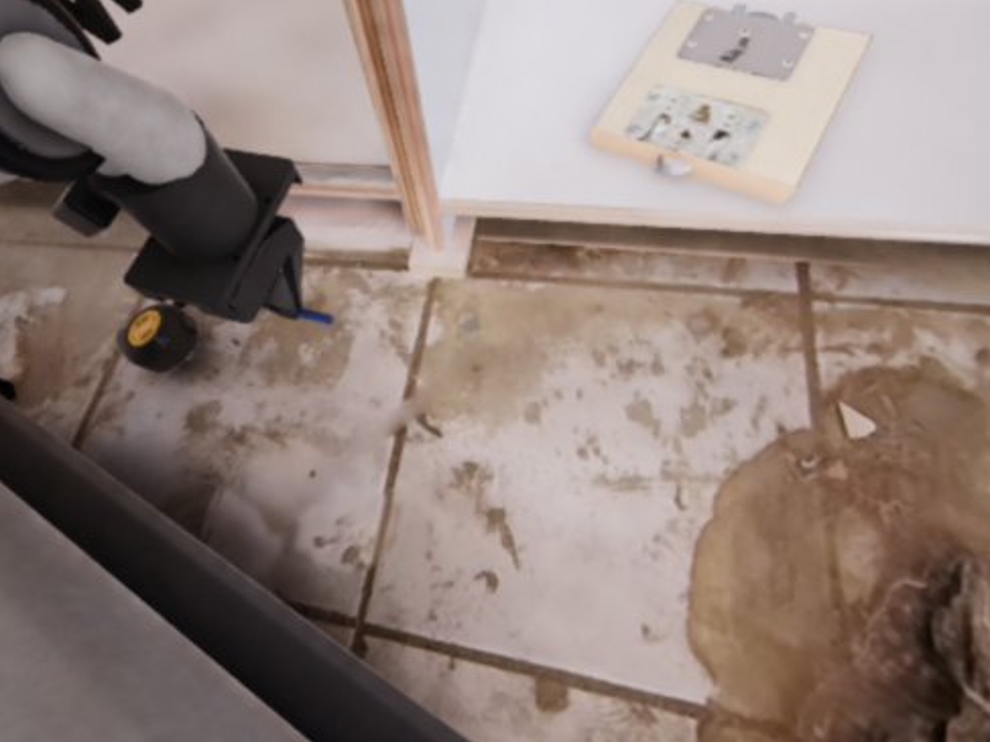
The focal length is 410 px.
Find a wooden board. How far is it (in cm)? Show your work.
Pixel: (696, 114)
Edge pixels: (632, 65), (831, 120)
Span in the image = √((831 − 632)² + (120 − 65)²) = 206 px
Real span ≈ 13.6 cm
Distance = focal length × real span / span in the image = 410 × 13.6 / 206 = 27.1 cm
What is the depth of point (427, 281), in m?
0.385
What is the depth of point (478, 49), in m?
0.366
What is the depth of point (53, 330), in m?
0.431
